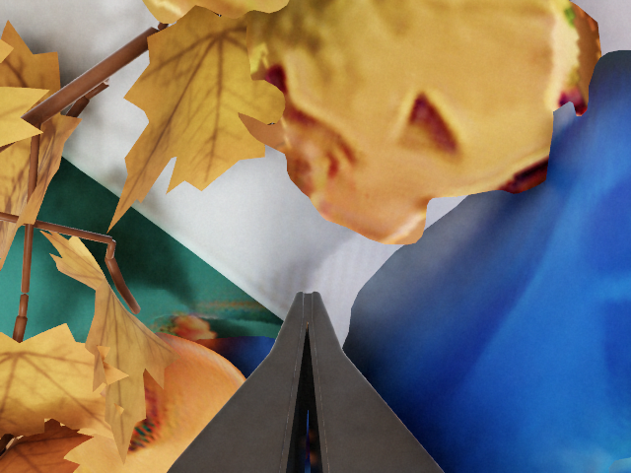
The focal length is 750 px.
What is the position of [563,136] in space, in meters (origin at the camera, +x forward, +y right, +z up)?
(0.152, 0.050, 0.020)

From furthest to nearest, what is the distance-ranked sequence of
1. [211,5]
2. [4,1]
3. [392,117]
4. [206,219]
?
1. [206,219]
2. [4,1]
3. [392,117]
4. [211,5]

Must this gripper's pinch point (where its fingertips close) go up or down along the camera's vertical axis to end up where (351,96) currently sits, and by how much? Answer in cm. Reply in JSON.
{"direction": "up", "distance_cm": 4.7}

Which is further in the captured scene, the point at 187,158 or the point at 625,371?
the point at 187,158

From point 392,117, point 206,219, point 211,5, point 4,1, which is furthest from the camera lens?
point 206,219

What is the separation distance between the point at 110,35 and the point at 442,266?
96 millimetres

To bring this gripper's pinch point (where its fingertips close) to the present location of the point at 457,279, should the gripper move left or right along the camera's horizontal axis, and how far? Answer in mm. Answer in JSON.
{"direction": "right", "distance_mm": 35}

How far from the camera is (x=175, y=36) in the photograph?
146 mm

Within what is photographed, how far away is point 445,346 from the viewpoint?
0.172 meters

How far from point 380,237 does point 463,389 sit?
40 millimetres

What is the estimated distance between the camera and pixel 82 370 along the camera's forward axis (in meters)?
0.172

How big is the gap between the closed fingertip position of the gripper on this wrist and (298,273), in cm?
3.3

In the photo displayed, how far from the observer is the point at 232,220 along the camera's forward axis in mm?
207

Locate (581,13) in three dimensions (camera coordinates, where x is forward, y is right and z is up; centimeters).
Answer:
(15.3, 5.4, 4.6)

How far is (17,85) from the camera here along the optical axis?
0.553ft

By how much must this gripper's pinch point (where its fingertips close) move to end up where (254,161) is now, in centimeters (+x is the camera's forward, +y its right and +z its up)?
(1.1, -1.4, 3.9)

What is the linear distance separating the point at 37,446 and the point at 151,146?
3.26 inches

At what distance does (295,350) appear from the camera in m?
0.158

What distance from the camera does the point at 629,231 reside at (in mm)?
129

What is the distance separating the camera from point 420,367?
0.176 meters

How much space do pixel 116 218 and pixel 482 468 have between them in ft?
0.308

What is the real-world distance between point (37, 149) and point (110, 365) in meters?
0.054

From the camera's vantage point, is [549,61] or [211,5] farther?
[549,61]

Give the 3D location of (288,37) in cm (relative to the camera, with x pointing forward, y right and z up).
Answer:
(14.9, -0.5, 4.0)

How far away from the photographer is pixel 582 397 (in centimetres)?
14.4

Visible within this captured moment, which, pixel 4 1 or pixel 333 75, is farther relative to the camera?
pixel 4 1

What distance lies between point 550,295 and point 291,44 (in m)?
0.072
